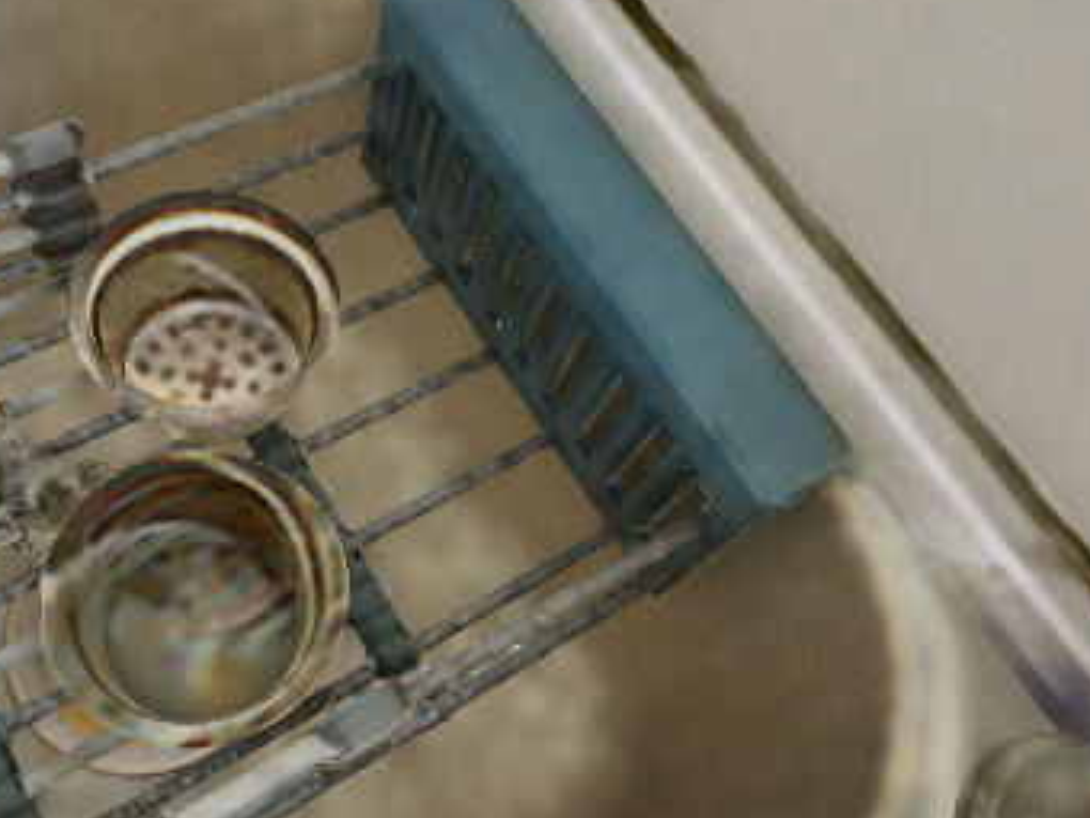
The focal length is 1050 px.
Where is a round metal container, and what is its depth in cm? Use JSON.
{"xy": [209, 559], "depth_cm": 31.7}
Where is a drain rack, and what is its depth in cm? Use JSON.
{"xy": [520, 88], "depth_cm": 30.9}
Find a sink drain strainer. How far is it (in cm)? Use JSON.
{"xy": [126, 341], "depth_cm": 33.9}
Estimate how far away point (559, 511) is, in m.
0.403
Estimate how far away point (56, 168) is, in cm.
30.1
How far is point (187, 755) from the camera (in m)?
0.401
